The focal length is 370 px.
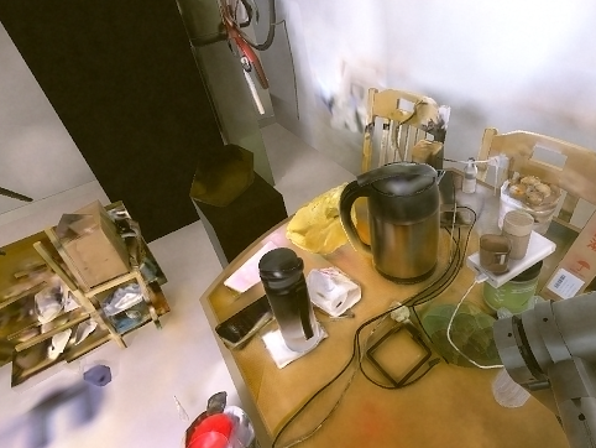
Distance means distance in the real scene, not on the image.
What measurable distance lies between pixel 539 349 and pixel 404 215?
43.7cm

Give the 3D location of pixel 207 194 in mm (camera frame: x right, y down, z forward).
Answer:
(-330, -111, 1411)

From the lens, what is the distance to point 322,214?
33.97 inches

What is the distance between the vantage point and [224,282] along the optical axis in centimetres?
91.2

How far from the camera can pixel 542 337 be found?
0.840ft

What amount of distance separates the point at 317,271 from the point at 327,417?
0.27 meters

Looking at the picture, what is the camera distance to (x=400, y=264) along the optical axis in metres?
0.76

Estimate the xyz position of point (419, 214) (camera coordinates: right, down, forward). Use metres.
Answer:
(0.234, -0.018, 0.677)

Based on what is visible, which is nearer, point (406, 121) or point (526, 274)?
point (526, 274)

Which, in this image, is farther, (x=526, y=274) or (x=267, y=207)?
(x=267, y=207)

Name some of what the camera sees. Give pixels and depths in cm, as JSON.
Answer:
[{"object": "small brown container", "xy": [495, 261], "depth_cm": 58.0}, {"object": "electric kettle", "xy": [392, 212], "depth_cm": 68.3}, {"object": "white tissue pack", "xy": [333, 298], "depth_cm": 75.2}]

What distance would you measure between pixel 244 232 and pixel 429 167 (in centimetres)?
96.6

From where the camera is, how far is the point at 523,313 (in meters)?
0.28

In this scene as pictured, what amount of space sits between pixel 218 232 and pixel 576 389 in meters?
1.33

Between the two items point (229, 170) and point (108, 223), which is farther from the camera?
point (108, 223)

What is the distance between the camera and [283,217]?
62.49 inches

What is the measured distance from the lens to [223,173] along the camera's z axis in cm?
139.4

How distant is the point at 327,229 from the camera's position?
85.8 cm
